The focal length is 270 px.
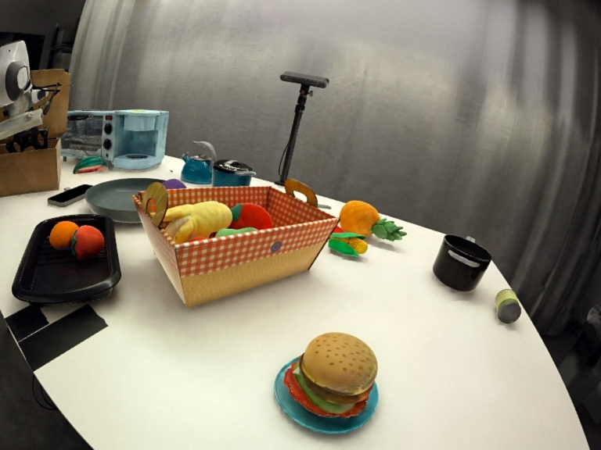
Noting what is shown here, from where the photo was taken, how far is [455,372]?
0.267 meters

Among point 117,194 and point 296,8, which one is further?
point 296,8

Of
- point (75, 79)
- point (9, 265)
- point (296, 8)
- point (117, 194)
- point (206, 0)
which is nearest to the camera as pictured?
point (9, 265)

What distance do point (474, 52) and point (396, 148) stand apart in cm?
70.7

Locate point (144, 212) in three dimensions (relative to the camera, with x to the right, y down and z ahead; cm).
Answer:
(-19.4, -1.6, 30.1)

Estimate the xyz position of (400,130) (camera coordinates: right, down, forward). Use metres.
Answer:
(0.499, -0.475, 1.246)

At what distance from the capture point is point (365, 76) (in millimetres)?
1211

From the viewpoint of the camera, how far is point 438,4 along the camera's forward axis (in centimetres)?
96.5

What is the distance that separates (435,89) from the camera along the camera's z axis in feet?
3.708

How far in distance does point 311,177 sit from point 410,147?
0.548 meters

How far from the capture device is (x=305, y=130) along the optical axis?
1.380 m

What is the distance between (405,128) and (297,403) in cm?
132.1

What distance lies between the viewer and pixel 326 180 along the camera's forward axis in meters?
1.430

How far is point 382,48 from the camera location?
113.9 cm

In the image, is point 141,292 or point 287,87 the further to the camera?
point 287,87

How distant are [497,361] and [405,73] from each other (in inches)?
51.54

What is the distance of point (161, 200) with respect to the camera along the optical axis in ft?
0.898
